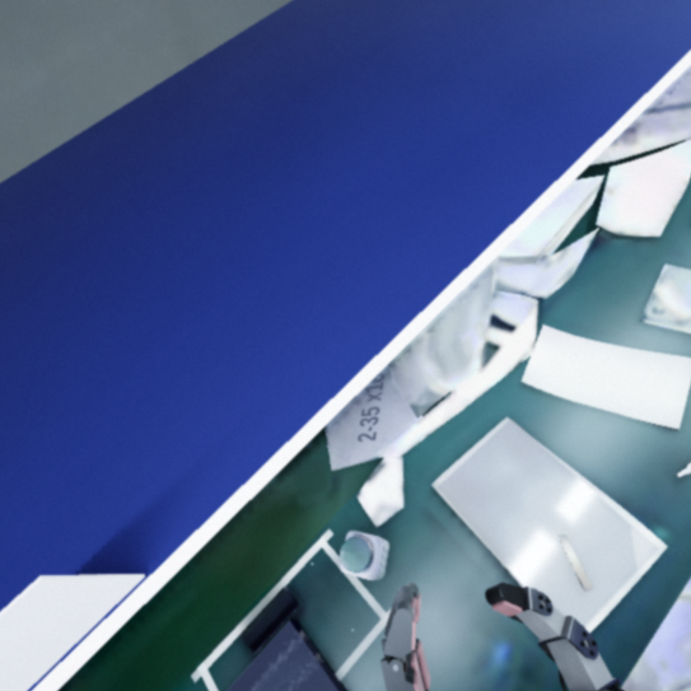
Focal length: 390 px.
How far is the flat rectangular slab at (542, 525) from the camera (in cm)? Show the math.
True size ≈ 15.7 cm
Edges: (506, 566), (581, 481)
Apparent size = sqrt((581 - 506)^2 + (566 - 481)^2) = 113 px
Distance from the camera = focal length * true size / apparent size = 390 * 15.7 / 113 = 54.2 cm
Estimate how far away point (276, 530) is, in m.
0.63
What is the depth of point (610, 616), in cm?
49.8
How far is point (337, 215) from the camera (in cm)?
38.2
